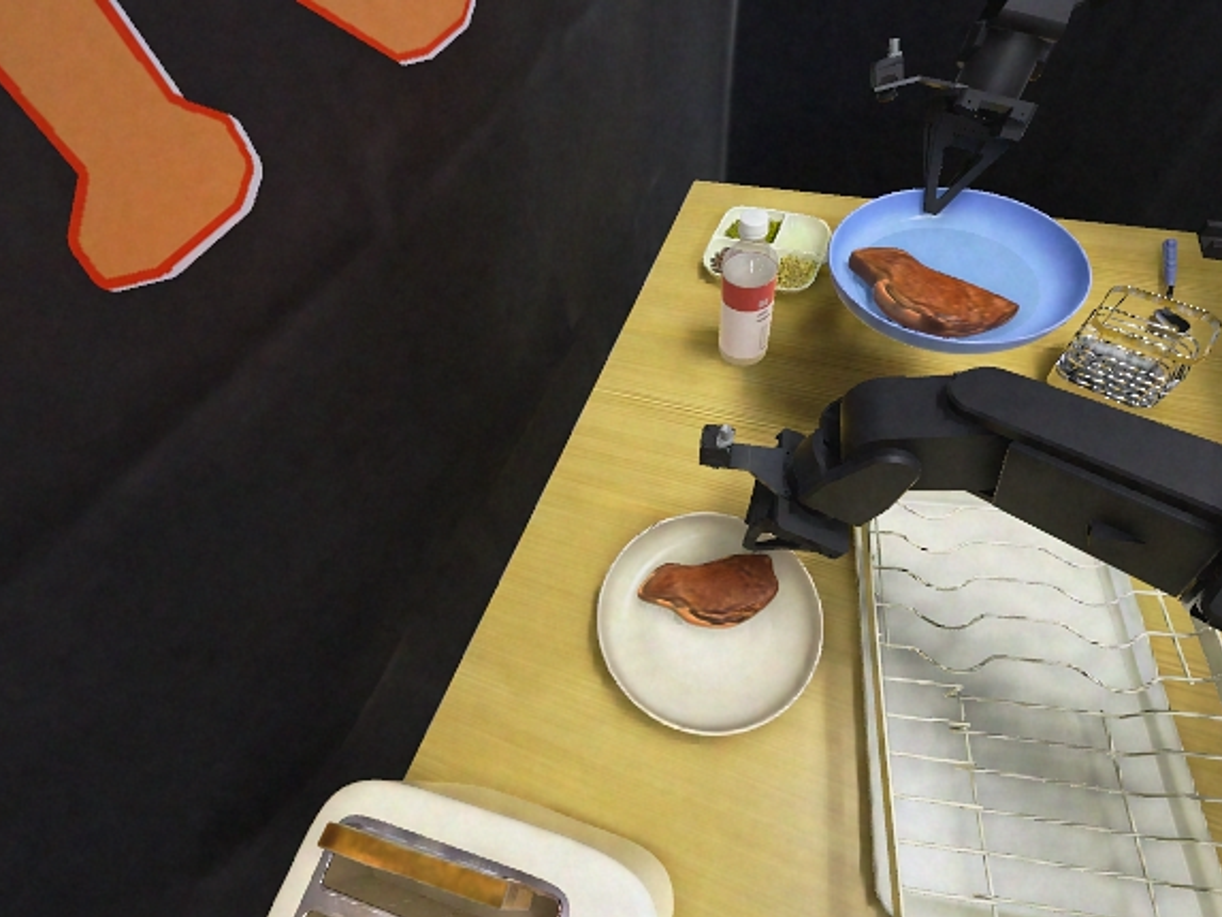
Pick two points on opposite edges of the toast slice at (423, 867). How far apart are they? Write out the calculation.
Physical span ≈ 13.3 cm
Opposite edges: (322, 833), (531, 904)
Apparent span = sqrt((531 - 322)^2 + (904 - 833)^2) = 221 px
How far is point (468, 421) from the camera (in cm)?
63.3
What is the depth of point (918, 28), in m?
1.192
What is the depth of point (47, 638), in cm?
32.2
